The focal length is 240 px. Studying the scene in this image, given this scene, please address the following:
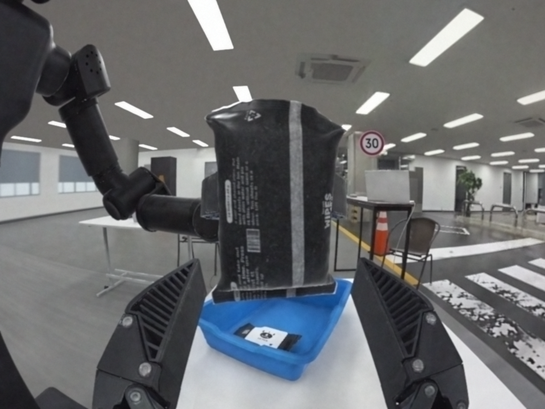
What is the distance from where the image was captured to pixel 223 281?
133 millimetres

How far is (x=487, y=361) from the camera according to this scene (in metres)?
0.831

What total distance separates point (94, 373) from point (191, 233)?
53.65 inches

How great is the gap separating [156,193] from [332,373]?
49.1 centimetres

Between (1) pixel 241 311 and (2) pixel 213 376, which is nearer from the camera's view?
(2) pixel 213 376

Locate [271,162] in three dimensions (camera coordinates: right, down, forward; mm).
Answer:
(0, -22, 123)

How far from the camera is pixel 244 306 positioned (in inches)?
20.09

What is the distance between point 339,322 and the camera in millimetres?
482

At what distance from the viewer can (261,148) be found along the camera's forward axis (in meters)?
0.123

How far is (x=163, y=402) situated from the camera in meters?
0.060

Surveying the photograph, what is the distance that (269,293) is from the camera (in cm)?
15.0

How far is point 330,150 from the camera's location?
0.416ft

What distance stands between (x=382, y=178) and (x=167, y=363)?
5.995ft

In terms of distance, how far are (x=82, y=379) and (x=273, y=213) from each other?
5.216 feet

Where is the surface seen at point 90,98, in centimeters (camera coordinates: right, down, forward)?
(-36.0, -20.9, 34.1)

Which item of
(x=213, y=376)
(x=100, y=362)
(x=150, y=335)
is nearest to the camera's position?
(x=100, y=362)

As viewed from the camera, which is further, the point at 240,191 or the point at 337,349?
the point at 337,349
